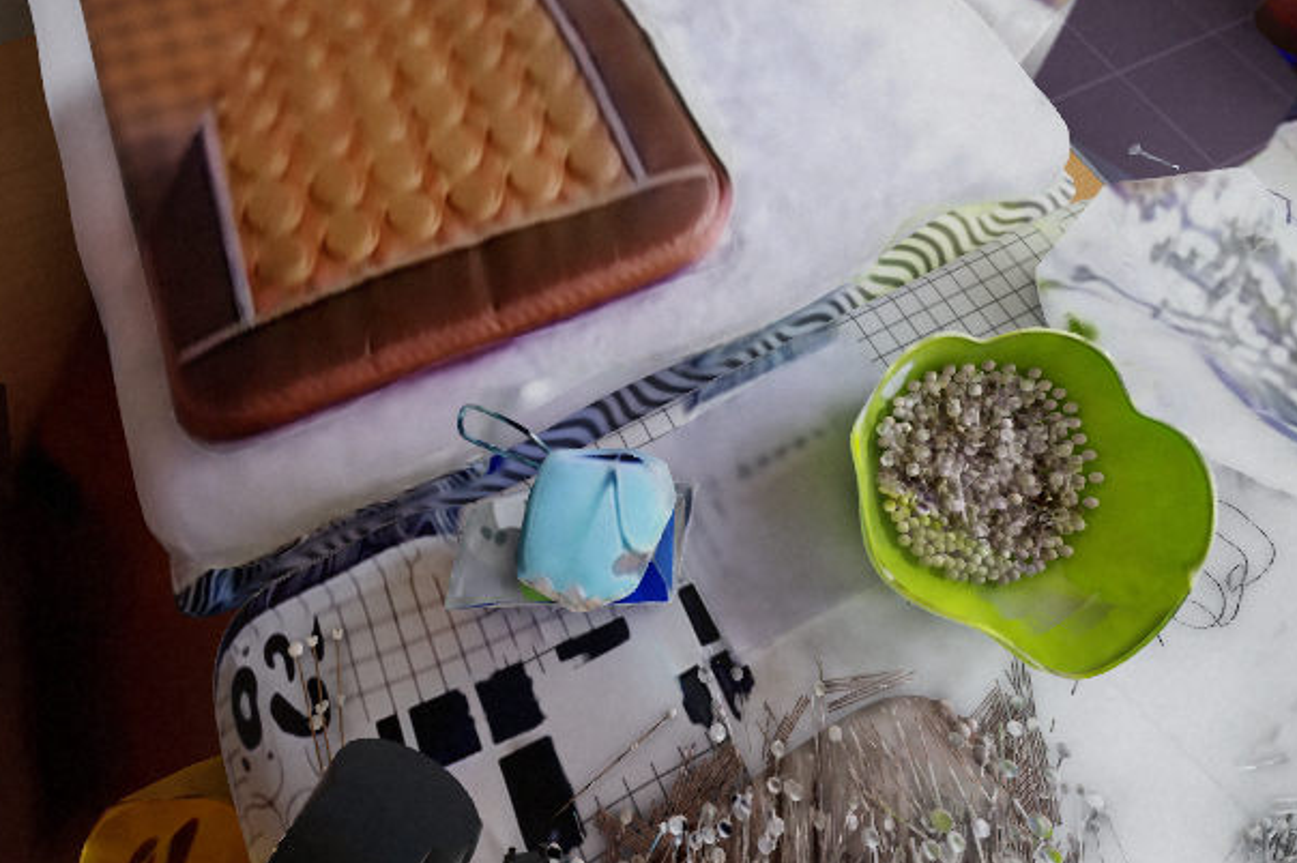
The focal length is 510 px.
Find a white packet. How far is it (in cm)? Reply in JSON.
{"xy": [1175, 262], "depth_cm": 37.9}
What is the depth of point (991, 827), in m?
0.283
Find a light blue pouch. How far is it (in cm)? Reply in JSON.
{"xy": [559, 550], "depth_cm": 28.6}
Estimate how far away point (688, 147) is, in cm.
45.5
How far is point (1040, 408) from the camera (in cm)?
39.2
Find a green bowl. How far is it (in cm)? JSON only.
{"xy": [1055, 619], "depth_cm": 34.8}
